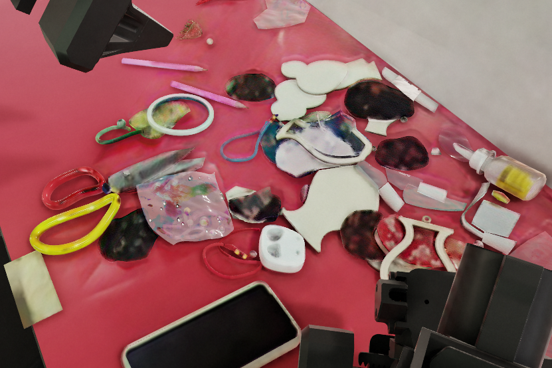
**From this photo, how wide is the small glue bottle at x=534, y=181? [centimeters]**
about 3.8 cm

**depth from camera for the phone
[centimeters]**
about 57.7 cm

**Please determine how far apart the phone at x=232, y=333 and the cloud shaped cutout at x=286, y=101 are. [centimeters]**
about 37.9 cm

